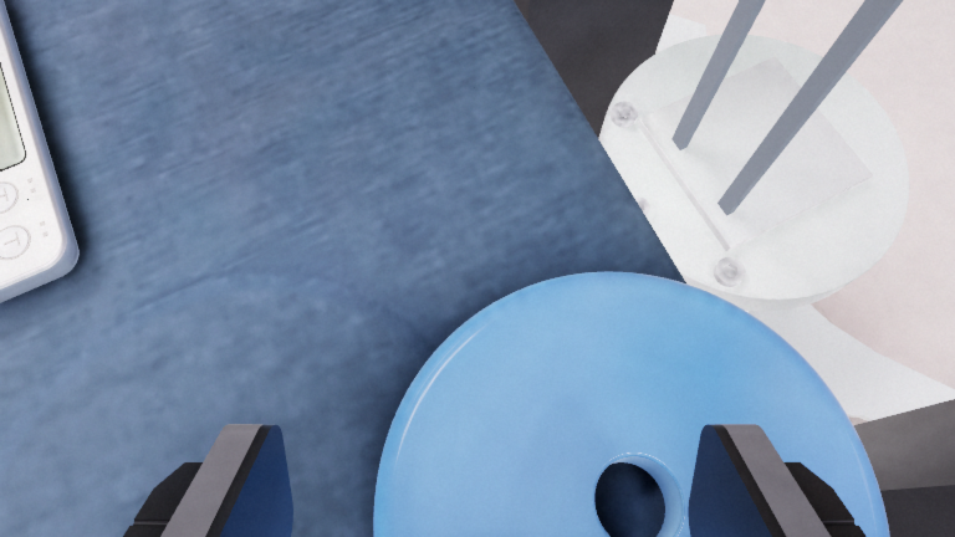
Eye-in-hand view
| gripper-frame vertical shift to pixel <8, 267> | up 0.3 cm |
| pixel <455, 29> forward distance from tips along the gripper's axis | 13.2 cm |
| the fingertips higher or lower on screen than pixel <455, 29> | lower |
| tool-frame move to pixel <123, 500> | left 8.2 cm / down 4.1 cm / forward 3.8 cm |
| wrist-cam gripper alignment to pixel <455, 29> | left 0.8 cm / up 5.3 cm |
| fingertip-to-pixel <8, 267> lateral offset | left 11.5 cm |
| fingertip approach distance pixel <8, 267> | 6.8 cm |
